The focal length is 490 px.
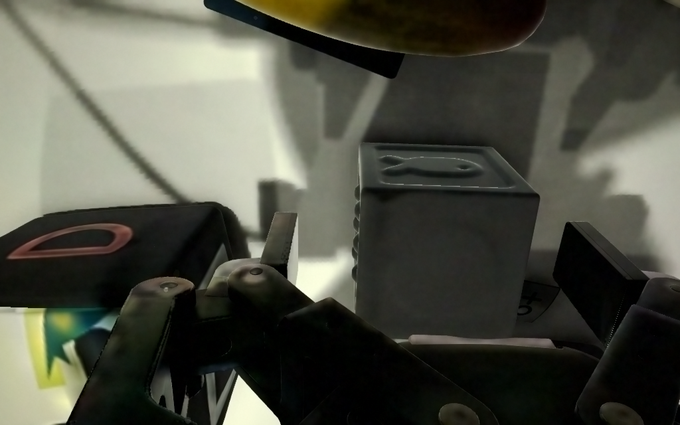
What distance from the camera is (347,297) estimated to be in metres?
0.23

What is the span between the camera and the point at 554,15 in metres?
0.18

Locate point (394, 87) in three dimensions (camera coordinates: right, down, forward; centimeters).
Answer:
(2.1, -4.7, 18.8)

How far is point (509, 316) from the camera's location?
0.530 ft

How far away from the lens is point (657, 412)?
0.245ft

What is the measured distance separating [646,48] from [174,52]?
0.17 m

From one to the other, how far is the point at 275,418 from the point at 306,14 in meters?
0.21

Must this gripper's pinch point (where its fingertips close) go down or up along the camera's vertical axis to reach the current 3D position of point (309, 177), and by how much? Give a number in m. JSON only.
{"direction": "up", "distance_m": 0.020}

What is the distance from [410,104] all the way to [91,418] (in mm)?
151

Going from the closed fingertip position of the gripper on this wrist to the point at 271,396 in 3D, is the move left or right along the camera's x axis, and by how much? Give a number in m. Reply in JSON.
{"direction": "left", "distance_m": 0.044}

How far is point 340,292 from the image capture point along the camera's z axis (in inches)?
8.81

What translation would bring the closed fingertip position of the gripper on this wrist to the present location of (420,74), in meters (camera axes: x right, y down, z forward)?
(0.001, -0.057, 0.014)

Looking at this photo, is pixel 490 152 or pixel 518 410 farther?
pixel 490 152

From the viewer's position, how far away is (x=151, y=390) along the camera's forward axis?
0.08 metres

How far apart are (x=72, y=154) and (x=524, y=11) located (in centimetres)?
17.8

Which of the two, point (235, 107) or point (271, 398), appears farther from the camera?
point (235, 107)

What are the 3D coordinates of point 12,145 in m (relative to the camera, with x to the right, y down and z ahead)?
(-0.133, -0.027, 0.201)

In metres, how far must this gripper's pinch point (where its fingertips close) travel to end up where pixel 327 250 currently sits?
0.06

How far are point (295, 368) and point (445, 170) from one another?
93 millimetres

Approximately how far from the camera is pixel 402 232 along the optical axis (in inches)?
5.94

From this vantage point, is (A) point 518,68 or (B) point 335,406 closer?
(B) point 335,406

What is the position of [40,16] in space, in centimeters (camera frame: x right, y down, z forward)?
(-11.0, -7.2, 18.1)

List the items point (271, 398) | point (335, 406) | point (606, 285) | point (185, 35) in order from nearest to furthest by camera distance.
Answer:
1. point (335, 406)
2. point (271, 398)
3. point (606, 285)
4. point (185, 35)

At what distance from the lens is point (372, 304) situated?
0.16 metres

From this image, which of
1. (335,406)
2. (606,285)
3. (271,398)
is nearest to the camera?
(335,406)

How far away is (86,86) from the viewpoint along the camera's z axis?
0.19m

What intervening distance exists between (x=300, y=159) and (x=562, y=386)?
0.14m
